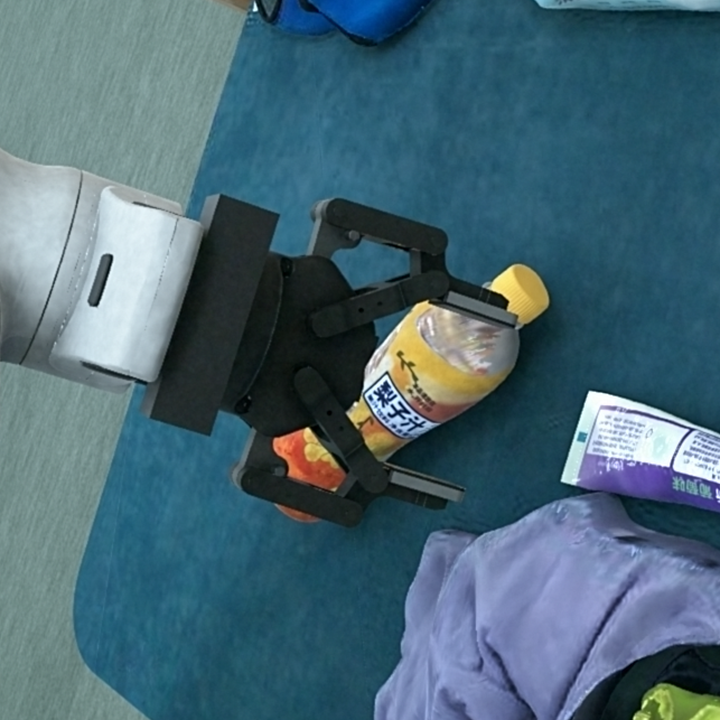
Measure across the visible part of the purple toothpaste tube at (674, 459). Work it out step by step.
Physical size ≈ 4.0 cm
Edge pixels: (662, 501), (685, 421)
Size in the image = √((685 - 662)² + (501 - 421)²) = 83 px
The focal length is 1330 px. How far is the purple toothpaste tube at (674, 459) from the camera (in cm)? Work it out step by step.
Depth = focal length × physical size / size in the image = 1330 × 4.0 / 83 = 64.1 cm
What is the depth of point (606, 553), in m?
0.63
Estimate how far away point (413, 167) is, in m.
0.90
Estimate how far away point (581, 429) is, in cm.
70.8
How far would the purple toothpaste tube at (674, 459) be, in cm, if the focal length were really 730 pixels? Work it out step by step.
Depth = focal length × physical size / size in the image = 730 × 4.0 / 83 = 35.2 cm
